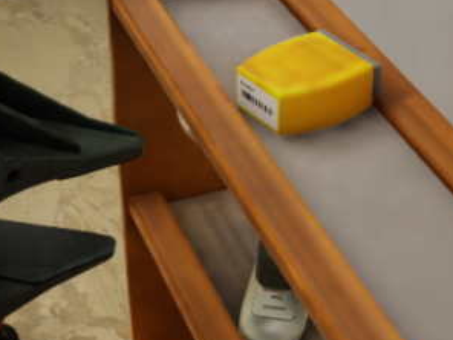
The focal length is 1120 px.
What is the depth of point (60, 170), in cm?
47.8
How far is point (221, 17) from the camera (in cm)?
57.6
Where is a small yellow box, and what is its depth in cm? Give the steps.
Location: (322, 69)
Opposite edges: (237, 103), (377, 62)
Size in the image = sqrt((377 - 237)^2 + (103 - 62)^2) = 146 px
Actual size ≈ 6.5 cm
Distance = focal length * actual size / size in the image = 1120 * 6.5 / 146 = 49.9 cm
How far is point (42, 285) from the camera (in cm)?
51.3
